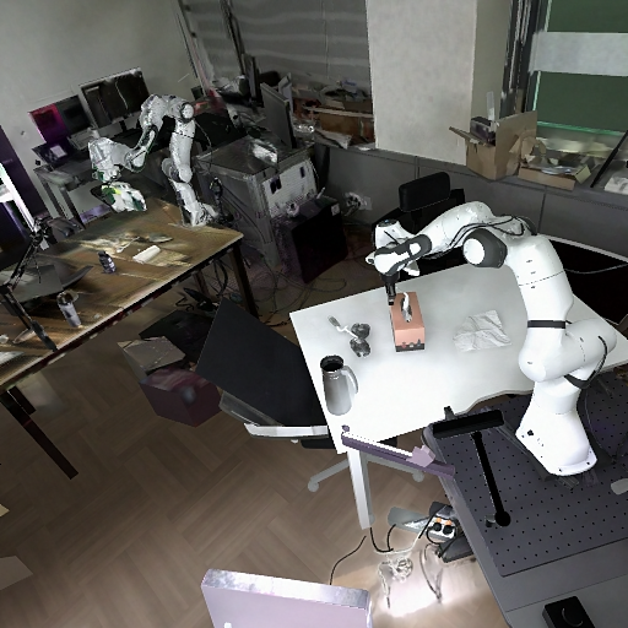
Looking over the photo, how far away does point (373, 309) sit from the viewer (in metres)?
2.15

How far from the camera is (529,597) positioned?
1.14 m

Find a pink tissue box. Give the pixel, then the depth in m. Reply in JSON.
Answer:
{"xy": [413, 329], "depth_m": 1.845}

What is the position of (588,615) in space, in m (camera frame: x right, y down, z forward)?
(0.638, 0.700, 1.093)

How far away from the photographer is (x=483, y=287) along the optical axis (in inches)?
84.96

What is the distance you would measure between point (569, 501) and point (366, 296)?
47.69 inches

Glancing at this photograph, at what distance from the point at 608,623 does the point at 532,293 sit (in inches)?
30.50

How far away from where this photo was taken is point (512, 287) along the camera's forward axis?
212.9cm

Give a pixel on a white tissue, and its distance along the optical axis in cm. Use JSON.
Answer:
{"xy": [487, 326], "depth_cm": 195.7}

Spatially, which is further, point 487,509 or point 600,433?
point 600,433

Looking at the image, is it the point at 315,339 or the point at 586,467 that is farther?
the point at 315,339

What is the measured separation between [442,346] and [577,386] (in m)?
0.72

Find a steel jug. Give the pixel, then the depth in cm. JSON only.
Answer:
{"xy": [335, 395], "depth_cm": 165.4}

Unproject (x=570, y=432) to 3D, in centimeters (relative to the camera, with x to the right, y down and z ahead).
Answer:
(70.1, 32.3, 128.2)

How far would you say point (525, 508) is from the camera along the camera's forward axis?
1.29m

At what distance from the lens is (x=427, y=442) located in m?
1.51

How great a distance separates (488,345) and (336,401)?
67.9 cm

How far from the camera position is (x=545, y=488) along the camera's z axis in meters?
1.32

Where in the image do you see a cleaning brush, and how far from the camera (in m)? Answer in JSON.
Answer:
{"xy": [357, 342], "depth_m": 1.929}

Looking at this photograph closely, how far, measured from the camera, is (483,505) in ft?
4.30

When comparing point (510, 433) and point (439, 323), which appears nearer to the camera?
point (510, 433)
